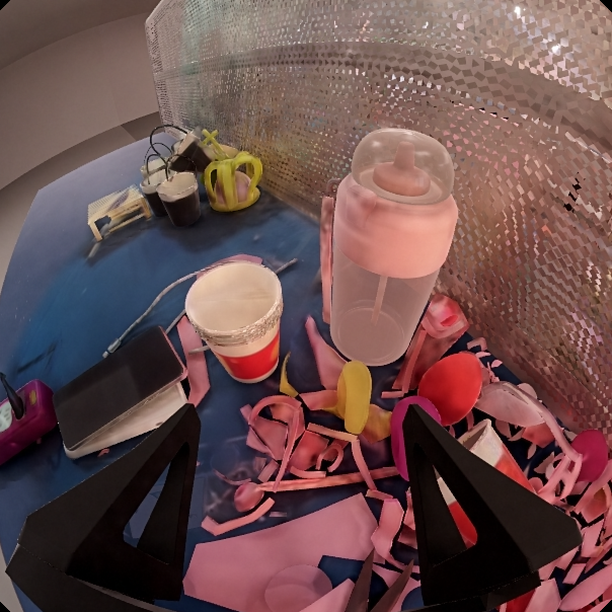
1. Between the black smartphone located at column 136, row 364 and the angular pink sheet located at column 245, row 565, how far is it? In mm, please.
207
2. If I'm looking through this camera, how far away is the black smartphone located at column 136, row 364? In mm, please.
251
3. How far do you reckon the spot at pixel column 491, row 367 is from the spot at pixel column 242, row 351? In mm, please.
241
